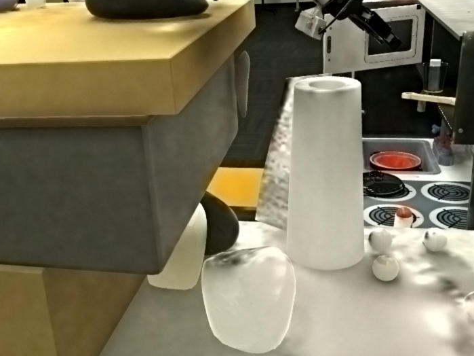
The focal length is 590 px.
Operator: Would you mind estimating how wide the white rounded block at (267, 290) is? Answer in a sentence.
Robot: The width of the white rounded block at (267, 290) is 80 mm.
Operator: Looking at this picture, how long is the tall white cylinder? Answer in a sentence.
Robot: End to end, the tall white cylinder spans about 203 mm.
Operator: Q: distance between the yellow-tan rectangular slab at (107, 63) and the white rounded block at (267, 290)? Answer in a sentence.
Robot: Taking depth into account, the yellow-tan rectangular slab at (107, 63) and the white rounded block at (267, 290) are 240 mm apart.
